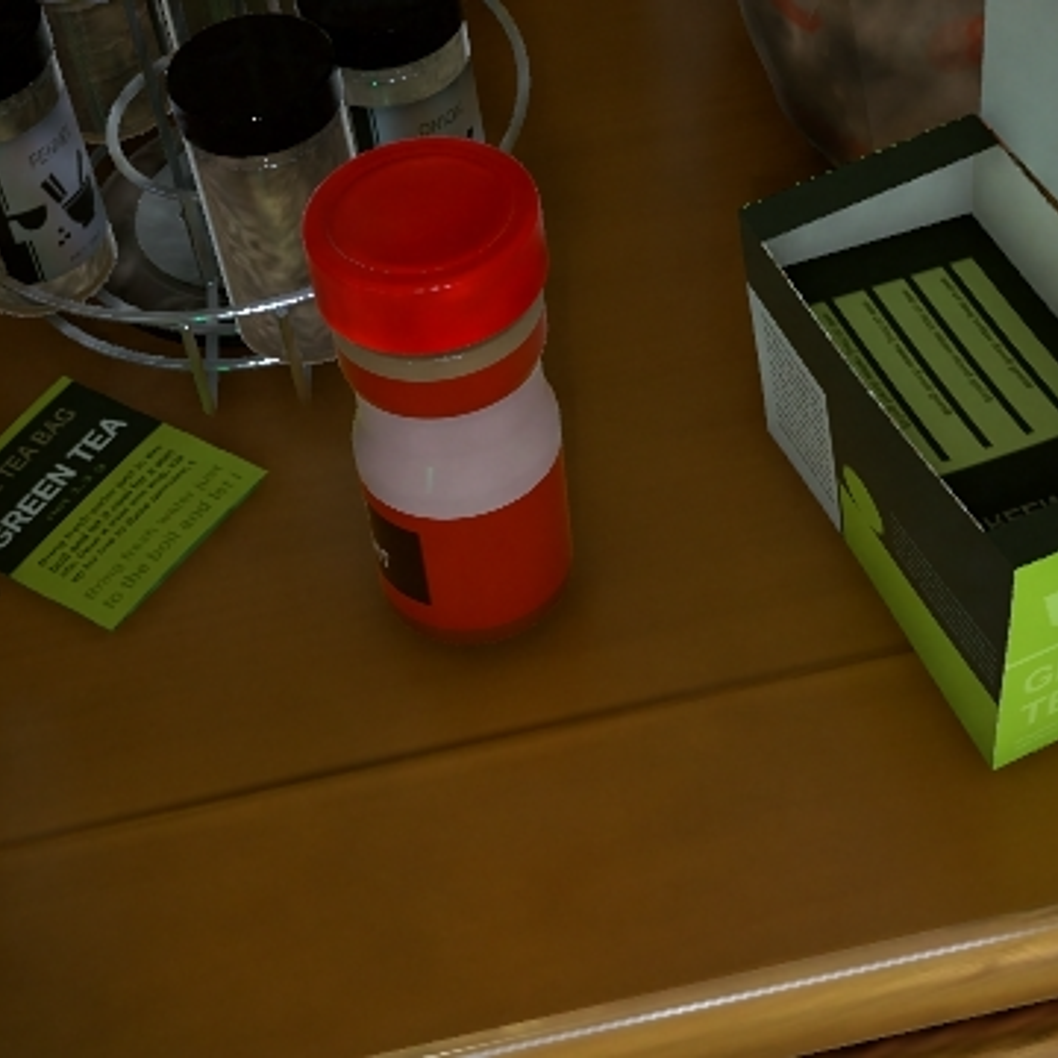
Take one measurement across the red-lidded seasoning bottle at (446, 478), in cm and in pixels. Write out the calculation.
Actual size: about 5.0 cm
Opposite edges: (362, 494), (563, 457)
Size in pixels = sqrt((563 - 362)^2 + (494 - 457)^2) = 204 px
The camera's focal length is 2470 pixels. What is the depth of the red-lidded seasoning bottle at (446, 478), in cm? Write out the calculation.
Depth = focal length * actual size / size in pixels = 2470 * 5.0 / 204 = 60.5 cm
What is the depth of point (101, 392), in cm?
71.5
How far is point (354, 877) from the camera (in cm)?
59.3
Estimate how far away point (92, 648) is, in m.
0.650
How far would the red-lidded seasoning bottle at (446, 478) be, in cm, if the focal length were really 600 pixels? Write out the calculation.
Depth = focal length * actual size / size in pixels = 600 * 5.0 / 204 = 14.7 cm
